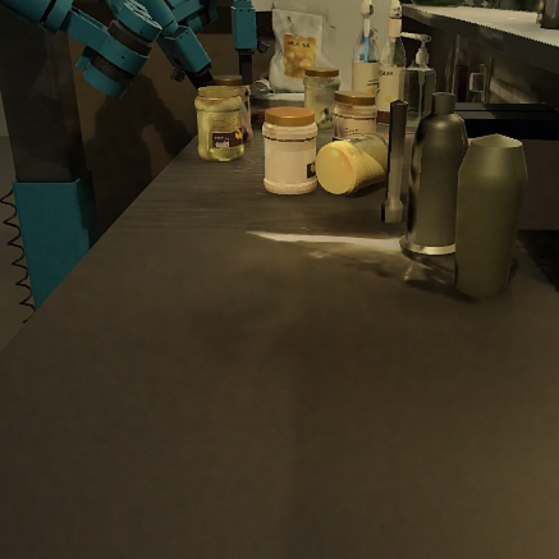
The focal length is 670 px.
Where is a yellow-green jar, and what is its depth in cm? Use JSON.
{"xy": [216, 138], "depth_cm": 142.7}
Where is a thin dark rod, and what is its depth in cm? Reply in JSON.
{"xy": [394, 202], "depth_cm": 109.5}
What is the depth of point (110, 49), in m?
1.139
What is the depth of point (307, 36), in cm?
195.2
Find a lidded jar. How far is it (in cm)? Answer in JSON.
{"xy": [289, 174], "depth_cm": 121.4}
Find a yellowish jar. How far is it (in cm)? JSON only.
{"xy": [360, 152], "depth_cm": 120.2}
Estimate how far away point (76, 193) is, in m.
1.500
